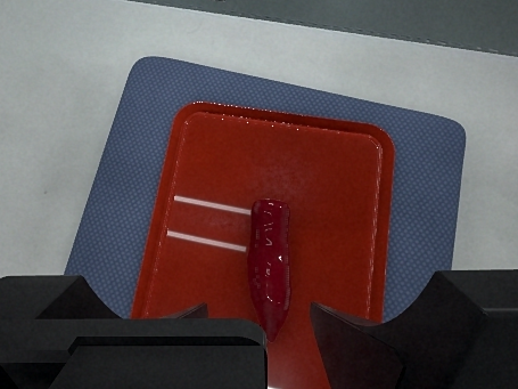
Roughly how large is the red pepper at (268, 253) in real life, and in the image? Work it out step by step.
True size ≈ 12.9 cm
Opposite edges: (267, 198), (271, 343)
Apparent size = sqrt((271 - 267)^2 + (343 - 198)^2) = 145 px
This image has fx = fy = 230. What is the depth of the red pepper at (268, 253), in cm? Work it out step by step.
Depth = focal length * true size / apparent size = 230 * 12.9 / 145 = 20.5 cm
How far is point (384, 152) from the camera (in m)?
0.268
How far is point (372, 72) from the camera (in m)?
0.327
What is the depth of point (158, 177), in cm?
28.0
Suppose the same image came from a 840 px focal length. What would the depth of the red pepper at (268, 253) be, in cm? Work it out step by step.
Depth = focal length * true size / apparent size = 840 * 12.9 / 145 = 74.7 cm
